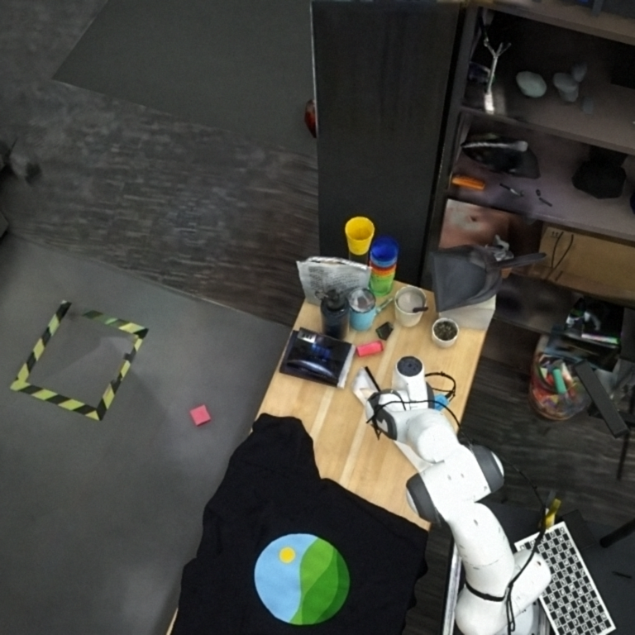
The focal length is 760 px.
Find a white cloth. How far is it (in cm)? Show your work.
Location: (365, 384)
Edge pixels: (354, 393), (373, 378)
Size in pixels = √((373 − 354)² + (393 − 378)²) = 24 px
True size ≈ 7.8 cm
Distance from the camera = focal length × true size / size in pixels = 760 × 7.8 / 24 = 247.0 cm
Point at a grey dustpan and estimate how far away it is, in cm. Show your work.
Location: (455, 278)
Edge pixels: (432, 282), (545, 257)
Size in pixels = √((545 − 432)² + (282 − 257)²) = 116 px
True size ≈ 34.6 cm
Distance from the camera = focal length × true size / size in pixels = 760 × 34.6 / 116 = 226.7 cm
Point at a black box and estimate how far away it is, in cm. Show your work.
Location: (317, 355)
Edge pixels: (292, 345), (346, 363)
Size in pixels = √((346 − 292)² + (363 − 345)²) = 57 px
True size ≈ 17.9 cm
Distance from the camera = focal length × true size / size in pixels = 760 × 17.9 / 57 = 238.7 cm
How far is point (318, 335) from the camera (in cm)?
240.9
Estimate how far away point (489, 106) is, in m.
2.20
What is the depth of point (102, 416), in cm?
343.1
